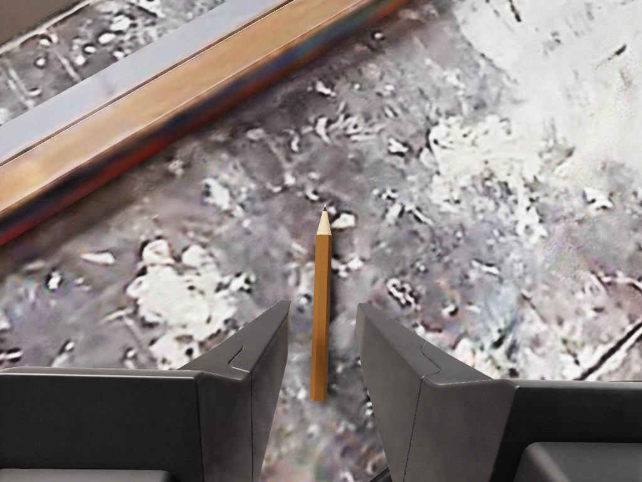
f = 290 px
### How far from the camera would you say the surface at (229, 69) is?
approx. 12.0 cm

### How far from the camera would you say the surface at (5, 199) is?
approx. 11.0 cm

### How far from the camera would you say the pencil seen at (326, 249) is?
approx. 12.6 cm

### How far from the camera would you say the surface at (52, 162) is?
approx. 11.2 cm

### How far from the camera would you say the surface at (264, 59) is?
approx. 12.2 cm

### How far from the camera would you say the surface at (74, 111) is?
approx. 11.5 cm

